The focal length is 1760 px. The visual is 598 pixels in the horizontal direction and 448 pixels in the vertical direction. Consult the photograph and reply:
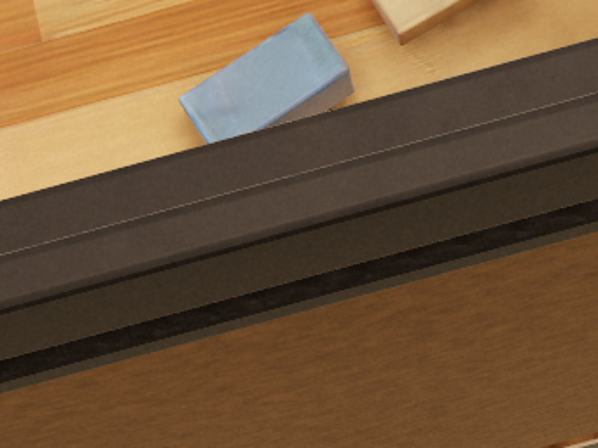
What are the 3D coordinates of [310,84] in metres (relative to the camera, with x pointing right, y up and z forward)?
(0.004, 0.052, 0.664)

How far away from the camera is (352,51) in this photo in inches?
27.40

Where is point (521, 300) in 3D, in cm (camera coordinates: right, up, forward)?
(4.6, -1.6, 36.0)

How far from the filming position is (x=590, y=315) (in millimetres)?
399

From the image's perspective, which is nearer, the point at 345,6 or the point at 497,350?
the point at 497,350

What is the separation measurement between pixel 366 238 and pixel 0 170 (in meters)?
0.440

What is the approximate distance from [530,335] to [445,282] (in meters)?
0.085

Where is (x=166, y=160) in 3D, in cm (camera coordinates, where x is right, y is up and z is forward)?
(-2.3, 1.1, 30.2)

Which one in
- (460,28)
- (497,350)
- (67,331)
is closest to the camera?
(67,331)

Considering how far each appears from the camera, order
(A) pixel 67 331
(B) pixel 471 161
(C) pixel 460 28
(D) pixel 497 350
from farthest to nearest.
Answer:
(C) pixel 460 28 → (D) pixel 497 350 → (A) pixel 67 331 → (B) pixel 471 161

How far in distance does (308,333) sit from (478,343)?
0.070 metres

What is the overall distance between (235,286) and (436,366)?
0.449ft

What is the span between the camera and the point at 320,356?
0.366 meters

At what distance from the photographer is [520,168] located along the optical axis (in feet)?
0.861

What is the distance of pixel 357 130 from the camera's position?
0.984 ft

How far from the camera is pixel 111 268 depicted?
264 millimetres

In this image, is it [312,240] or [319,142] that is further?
[319,142]

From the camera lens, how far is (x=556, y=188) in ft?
0.911

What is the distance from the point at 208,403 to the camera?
39.0cm

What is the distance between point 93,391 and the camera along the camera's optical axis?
34.7 centimetres

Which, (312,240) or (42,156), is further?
(42,156)

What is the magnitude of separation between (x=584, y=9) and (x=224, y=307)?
0.426 metres
